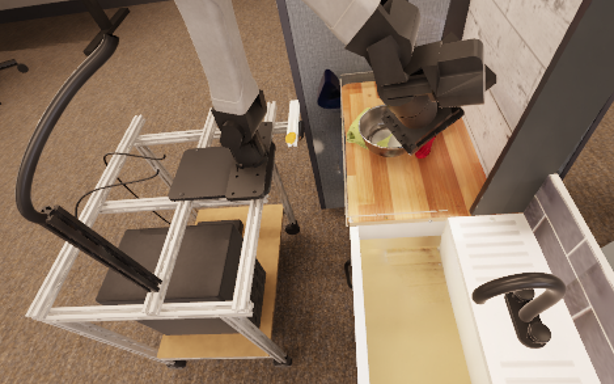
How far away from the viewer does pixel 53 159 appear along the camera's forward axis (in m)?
1.655

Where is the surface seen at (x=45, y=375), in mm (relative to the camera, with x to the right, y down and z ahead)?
(-784, 550, 1021)

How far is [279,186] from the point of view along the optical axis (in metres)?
0.935

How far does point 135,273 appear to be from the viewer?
47.8 cm

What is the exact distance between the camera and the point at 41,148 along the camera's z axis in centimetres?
32.1

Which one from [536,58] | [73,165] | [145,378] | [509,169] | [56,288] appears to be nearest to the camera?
[536,58]

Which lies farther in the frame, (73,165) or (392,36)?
(73,165)

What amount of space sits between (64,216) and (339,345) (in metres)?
0.774

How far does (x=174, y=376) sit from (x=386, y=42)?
3.389 feet

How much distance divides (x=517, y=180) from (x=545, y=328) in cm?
19.1

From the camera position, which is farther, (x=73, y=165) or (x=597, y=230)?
(x=73, y=165)

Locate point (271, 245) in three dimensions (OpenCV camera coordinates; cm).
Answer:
(-10.1, 15.6, 95.5)

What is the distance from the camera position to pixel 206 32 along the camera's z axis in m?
0.411

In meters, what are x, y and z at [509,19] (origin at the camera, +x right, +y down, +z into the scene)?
(0.282, -0.240, 0.427)

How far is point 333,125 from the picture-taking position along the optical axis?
0.909 m

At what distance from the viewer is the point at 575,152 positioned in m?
0.958

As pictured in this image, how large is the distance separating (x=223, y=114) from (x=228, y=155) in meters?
0.170

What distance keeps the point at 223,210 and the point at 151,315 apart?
0.555m

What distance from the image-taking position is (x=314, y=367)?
89.9 cm

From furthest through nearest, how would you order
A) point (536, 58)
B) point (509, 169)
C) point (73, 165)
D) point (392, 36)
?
point (73, 165), point (509, 169), point (536, 58), point (392, 36)

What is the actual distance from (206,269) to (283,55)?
5.214 ft

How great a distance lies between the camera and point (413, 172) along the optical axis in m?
0.585
